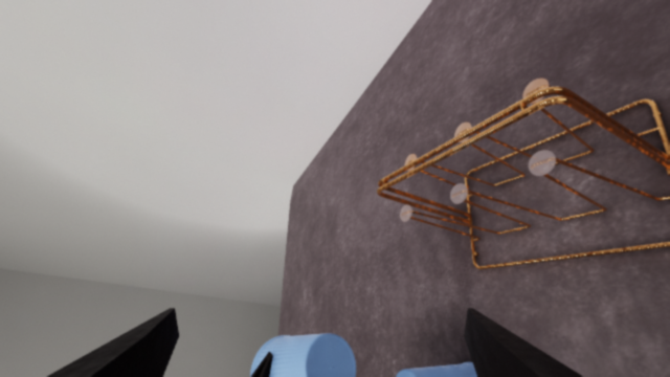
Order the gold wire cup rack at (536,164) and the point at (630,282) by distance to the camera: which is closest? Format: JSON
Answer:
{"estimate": "gold wire cup rack at (536,164)"}
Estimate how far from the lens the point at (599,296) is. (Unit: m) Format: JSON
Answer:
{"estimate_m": 0.31}
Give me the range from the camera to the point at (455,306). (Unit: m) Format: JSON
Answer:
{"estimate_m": 0.46}
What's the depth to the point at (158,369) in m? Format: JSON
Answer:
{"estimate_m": 0.09}
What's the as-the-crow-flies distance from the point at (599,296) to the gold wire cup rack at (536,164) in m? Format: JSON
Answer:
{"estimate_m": 0.17}
